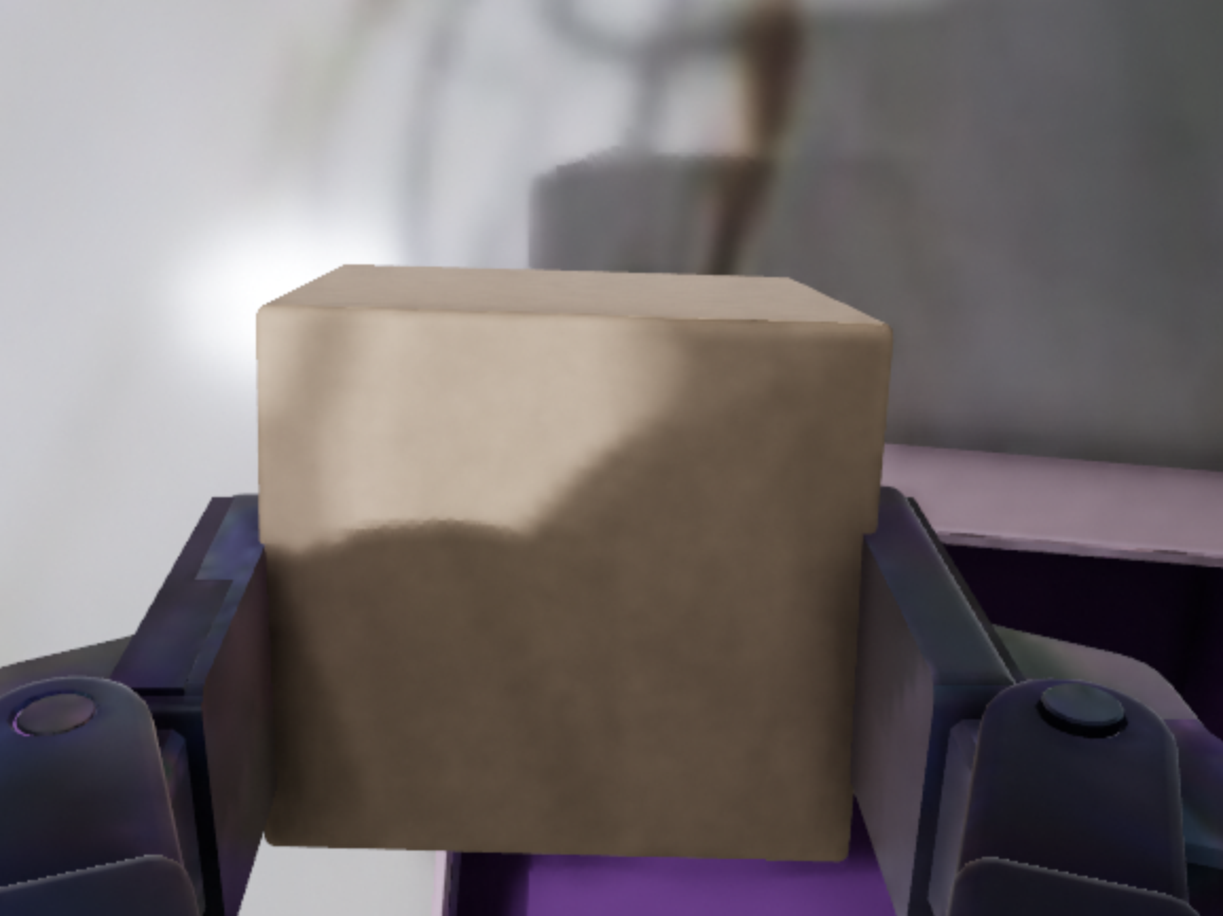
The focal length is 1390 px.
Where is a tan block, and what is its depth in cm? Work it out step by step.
Position in the image: (663, 606)
Endpoints: (266, 554), (860, 570)
Span in pixels = sqrt((860 - 266)^2 + (570 - 554)^2) = 594 px
True span: about 5.0 cm
Distance from the camera = focal length * true span / span in pixels = 1390 * 5.0 / 594 = 11.7 cm
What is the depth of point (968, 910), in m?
0.066
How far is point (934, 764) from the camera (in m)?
0.098
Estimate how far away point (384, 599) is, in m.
0.119
